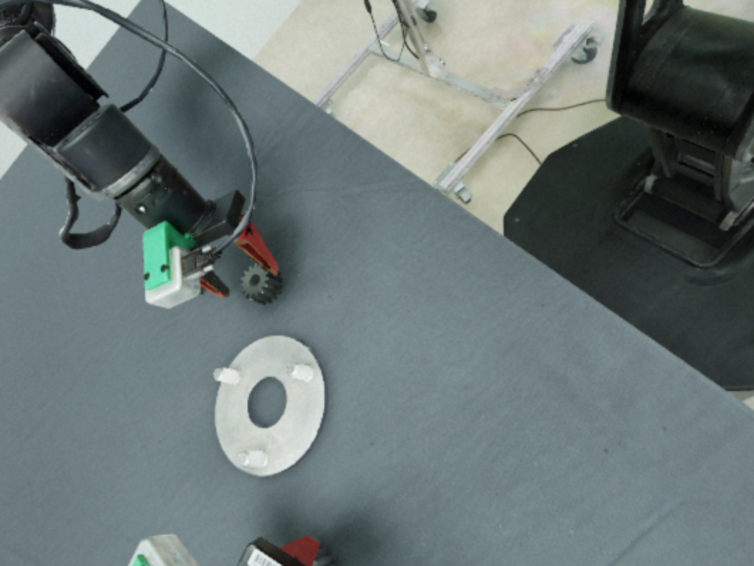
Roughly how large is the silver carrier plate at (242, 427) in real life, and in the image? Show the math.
Real span ≈ 13.6 cm
Opposite edges: (269, 337), (273, 474)
Apparent span = √((273 - 269)² + (474 - 337)²) = 137 px
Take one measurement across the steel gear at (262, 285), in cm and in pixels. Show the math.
Real span ≈ 4.7 cm
Opposite edges: (242, 277), (281, 293)
Apparent span = √((281 - 242)² + (293 - 277)²) = 42 px
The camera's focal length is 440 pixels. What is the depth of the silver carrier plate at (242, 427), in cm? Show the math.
Depth = focal length · real span / apparent span = 440 · 13.6 / 137 = 43.7 cm
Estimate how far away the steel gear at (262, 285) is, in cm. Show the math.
Depth = focal length · real span / apparent span = 440 · 4.7 / 42 = 49.2 cm
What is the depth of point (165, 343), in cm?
55.3
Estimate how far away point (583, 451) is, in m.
0.309
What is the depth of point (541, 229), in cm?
96.6
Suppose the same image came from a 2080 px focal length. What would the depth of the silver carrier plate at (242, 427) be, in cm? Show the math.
Depth = focal length · real span / apparent span = 2080 · 13.6 / 137 = 206.5 cm
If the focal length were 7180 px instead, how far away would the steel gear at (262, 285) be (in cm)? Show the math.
Depth = focal length · real span / apparent span = 7180 · 4.7 / 42 = 803.5 cm
